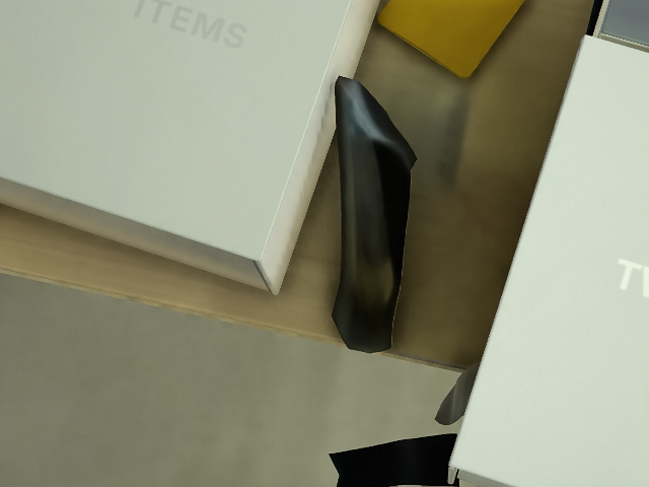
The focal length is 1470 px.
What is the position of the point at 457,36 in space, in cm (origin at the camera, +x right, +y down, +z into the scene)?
(7.2, -11.1, 78.9)

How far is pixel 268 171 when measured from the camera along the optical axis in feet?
2.22

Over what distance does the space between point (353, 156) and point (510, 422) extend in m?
0.18

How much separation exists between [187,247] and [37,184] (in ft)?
0.26

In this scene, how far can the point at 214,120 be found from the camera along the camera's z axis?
683 mm

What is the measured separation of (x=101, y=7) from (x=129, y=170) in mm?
81

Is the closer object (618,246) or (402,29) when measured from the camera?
(618,246)

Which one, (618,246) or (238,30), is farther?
(238,30)

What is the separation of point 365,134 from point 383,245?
60 mm

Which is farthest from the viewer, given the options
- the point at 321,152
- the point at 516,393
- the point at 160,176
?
the point at 321,152

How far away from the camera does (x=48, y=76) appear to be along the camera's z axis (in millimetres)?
691

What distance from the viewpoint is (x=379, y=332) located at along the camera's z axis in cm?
75.3

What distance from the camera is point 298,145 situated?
678 millimetres

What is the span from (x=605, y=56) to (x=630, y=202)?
0.06 meters

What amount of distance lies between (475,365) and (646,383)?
139mm

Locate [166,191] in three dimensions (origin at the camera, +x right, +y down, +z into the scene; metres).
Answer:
(-0.073, -0.024, 0.678)

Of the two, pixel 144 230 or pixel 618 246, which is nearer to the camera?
pixel 618 246

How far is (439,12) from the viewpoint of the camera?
0.79 metres

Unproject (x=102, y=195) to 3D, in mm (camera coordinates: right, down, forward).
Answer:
(-102, -22, 679)

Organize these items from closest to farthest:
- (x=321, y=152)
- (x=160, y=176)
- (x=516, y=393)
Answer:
(x=516, y=393) < (x=160, y=176) < (x=321, y=152)

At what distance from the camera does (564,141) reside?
0.61 meters

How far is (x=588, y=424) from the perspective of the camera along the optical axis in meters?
0.59

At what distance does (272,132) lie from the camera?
0.68 meters
